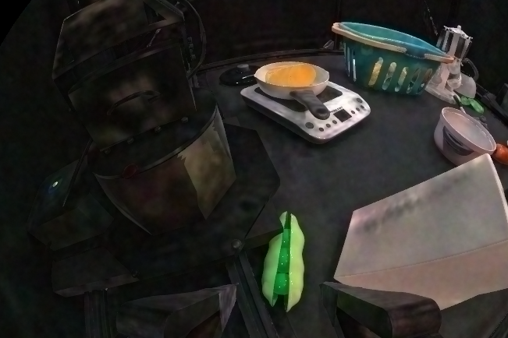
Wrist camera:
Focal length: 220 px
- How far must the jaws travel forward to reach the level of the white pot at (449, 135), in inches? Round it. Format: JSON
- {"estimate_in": 6}
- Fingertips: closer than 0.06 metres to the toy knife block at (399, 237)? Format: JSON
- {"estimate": false}
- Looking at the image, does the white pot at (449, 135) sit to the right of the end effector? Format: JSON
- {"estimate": true}
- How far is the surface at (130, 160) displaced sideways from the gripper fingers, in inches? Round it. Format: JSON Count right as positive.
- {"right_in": -4}
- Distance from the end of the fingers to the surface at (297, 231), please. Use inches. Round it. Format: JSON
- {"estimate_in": 3}
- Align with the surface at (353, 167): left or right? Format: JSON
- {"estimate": "right"}
